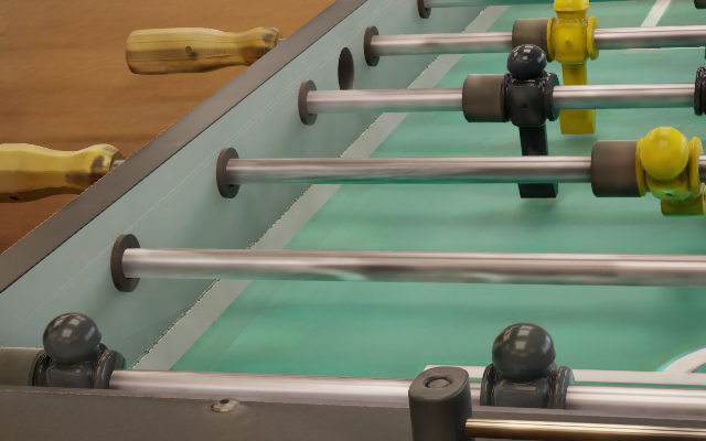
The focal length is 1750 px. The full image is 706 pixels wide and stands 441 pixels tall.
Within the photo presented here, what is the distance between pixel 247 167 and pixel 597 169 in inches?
8.42

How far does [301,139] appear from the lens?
118.9cm

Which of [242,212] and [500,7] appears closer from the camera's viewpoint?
[242,212]

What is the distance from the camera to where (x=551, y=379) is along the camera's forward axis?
2.317ft

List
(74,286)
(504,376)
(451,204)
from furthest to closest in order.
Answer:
(451,204) > (74,286) > (504,376)

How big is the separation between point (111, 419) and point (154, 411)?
0.016 metres

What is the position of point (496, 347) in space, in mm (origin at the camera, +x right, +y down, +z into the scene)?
(58, 51, 702)

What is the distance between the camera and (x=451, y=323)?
3.270 ft

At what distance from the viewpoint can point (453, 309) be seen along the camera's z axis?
40.02 inches

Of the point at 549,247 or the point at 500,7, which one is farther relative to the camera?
the point at 500,7

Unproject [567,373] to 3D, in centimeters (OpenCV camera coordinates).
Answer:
(8.7, 6.2, 70.9)

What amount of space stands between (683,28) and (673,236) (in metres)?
0.220

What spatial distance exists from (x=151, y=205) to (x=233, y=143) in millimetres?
123

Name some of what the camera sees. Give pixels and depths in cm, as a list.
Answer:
- foosball rod (555, 34): 126.8 cm

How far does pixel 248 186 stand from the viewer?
109.9cm

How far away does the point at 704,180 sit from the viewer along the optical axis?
0.967m

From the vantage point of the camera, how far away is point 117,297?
0.925 meters

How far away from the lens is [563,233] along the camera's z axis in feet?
3.662
